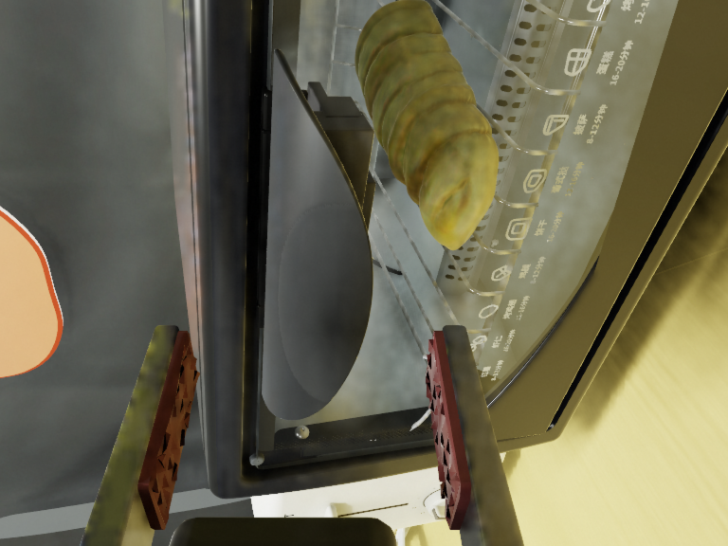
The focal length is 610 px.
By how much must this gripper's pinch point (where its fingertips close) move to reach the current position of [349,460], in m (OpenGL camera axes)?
(0.006, -0.066, -0.134)

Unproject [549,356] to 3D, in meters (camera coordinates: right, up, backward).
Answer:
(0.079, -0.036, -0.266)

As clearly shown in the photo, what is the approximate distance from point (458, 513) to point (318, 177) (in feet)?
0.243

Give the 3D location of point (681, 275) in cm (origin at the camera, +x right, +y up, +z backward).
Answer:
(13.3, -0.1, -26.5)

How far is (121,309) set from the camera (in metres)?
0.739

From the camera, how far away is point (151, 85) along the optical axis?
572 mm

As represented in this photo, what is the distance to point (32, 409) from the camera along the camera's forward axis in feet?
2.708

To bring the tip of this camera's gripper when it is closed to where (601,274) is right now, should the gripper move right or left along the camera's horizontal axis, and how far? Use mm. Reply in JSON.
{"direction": "right", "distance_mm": 103}

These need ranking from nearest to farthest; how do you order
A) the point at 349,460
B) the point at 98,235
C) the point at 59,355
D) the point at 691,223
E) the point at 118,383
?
the point at 691,223 → the point at 349,460 → the point at 98,235 → the point at 59,355 → the point at 118,383

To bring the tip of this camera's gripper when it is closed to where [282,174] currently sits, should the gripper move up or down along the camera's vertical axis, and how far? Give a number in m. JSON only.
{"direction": "up", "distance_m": 0.042}

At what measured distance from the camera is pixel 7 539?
33.71 inches

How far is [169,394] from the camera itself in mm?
125

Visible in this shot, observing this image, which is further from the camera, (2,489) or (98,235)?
(2,489)

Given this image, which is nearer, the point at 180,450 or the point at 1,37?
the point at 180,450

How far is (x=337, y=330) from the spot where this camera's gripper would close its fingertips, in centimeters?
1.8

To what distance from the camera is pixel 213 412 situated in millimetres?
226

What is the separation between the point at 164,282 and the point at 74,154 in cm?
18.2

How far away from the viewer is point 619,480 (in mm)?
312

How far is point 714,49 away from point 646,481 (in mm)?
199

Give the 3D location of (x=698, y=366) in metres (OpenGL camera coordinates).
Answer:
(0.138, -0.039, -0.260)

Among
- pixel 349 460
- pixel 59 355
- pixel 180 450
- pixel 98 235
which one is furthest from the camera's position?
pixel 59 355

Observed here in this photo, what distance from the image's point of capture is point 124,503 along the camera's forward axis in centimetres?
10.6

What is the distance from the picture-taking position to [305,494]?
35.8 centimetres

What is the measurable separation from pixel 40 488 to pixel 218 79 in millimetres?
1025

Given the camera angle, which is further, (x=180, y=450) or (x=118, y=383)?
(x=118, y=383)

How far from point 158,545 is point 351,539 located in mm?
926

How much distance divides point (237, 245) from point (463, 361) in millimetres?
79
